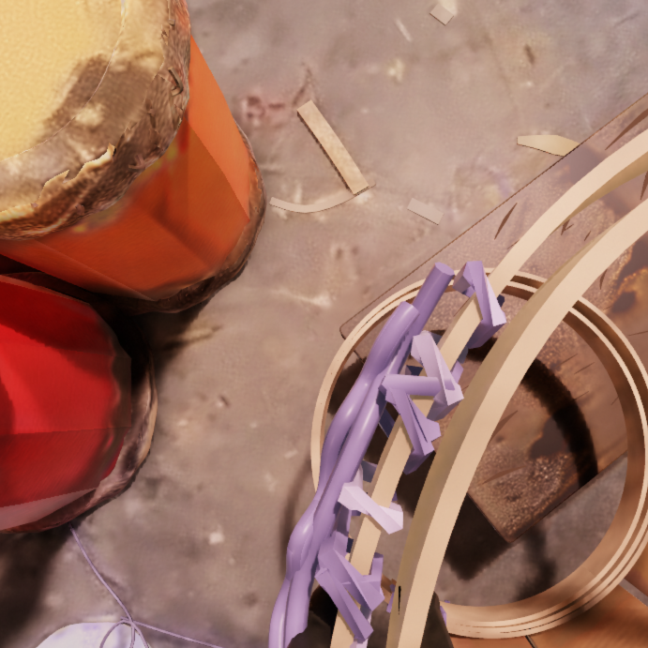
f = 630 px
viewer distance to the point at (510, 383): 3.1 inches
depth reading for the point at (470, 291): 4.0 inches
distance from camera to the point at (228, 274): 19.3 inches
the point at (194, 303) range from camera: 19.4 inches
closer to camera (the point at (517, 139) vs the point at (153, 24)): the point at (153, 24)
